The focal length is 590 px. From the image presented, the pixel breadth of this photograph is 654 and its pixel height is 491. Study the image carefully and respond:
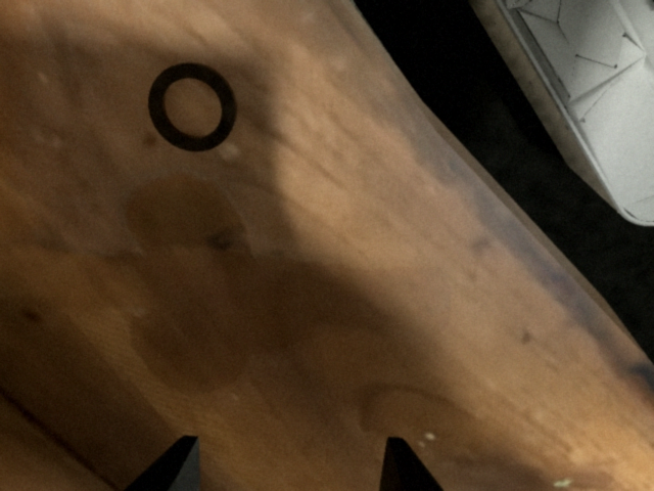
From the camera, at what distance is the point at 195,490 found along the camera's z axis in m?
0.109

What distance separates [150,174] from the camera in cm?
14.2

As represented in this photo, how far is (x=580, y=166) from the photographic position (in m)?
0.732

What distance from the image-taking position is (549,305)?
15.2 centimetres

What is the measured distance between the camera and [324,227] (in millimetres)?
146

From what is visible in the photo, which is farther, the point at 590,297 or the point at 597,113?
the point at 597,113

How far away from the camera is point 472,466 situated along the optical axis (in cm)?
17.6

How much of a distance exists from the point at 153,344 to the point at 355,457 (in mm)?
68

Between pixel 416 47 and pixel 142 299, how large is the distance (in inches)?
30.17

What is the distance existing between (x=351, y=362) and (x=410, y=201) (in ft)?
0.161

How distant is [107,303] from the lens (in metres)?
0.158

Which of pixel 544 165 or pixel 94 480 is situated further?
pixel 544 165

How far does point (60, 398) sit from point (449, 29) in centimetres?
78.3

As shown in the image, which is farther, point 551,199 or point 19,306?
point 551,199

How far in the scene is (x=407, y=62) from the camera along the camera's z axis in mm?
852

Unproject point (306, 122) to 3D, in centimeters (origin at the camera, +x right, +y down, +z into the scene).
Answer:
(-0.5, -2.8, 13.5)

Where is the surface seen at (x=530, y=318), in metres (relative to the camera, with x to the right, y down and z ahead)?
(0.053, 0.019, 0.154)

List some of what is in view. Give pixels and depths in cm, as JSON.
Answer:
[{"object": "black washer", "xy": [200, 145], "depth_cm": 13.6}]
